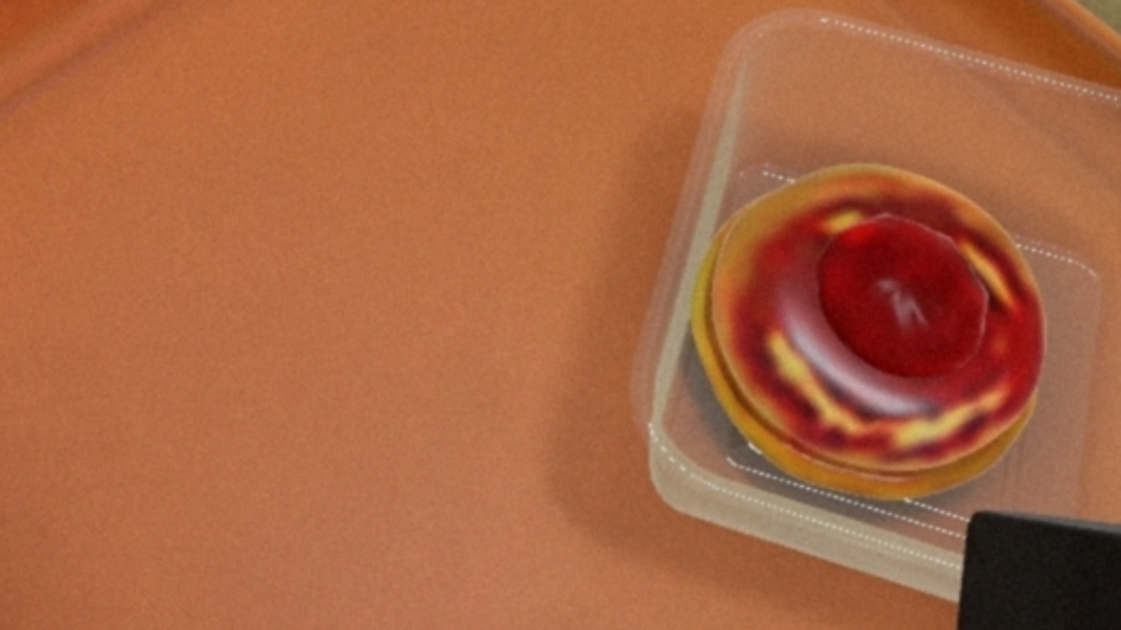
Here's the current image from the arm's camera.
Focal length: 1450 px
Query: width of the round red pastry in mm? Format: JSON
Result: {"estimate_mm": 43}
